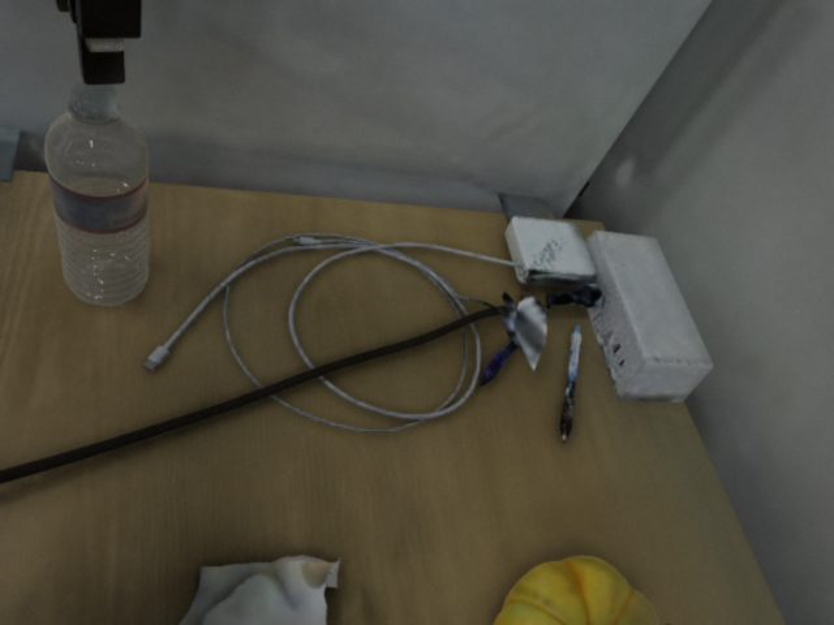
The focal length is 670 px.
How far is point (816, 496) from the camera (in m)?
0.648
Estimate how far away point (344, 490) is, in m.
0.518
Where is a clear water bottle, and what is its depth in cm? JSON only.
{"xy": [108, 223], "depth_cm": 46.8}
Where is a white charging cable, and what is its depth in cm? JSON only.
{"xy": [155, 361], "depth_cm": 52.6}
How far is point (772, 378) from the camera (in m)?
0.698
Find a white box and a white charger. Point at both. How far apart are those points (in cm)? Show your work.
White box: pixel (644, 292), depth: about 67.9 cm
White charger: pixel (567, 253), depth: about 71.2 cm
Offset in the image plane: about 8.3 cm
Depth offset = 71.2 - 67.9 = 3.3 cm
Total distance = sqrt(offset in the image plane^2 + depth offset^2) = sqrt(8.3^2 + 3.3^2) = 8.9 cm
